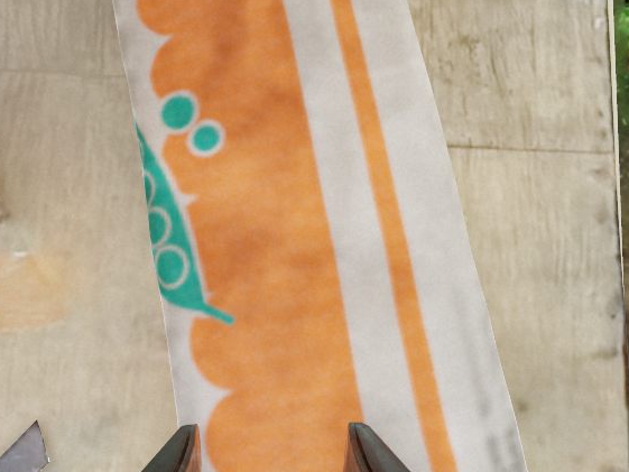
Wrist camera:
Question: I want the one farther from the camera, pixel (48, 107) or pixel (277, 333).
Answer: The more distant is pixel (48, 107).

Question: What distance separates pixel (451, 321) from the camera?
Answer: About 129mm.

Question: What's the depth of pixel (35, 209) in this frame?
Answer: I'd say 237mm.

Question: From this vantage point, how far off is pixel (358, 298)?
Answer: About 129mm.

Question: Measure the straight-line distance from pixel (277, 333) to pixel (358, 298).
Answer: That's roughly 23mm.

